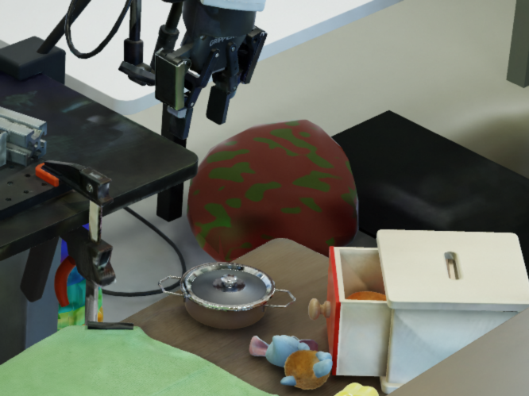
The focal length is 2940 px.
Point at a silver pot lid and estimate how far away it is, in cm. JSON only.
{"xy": [206, 282], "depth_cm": 311.1}
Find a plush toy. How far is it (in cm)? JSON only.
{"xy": [301, 352], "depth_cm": 301.1}
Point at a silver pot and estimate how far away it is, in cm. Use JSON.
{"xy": [245, 315], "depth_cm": 308.6}
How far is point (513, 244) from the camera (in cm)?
308.3
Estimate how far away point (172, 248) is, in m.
4.592
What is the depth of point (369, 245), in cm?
465.8
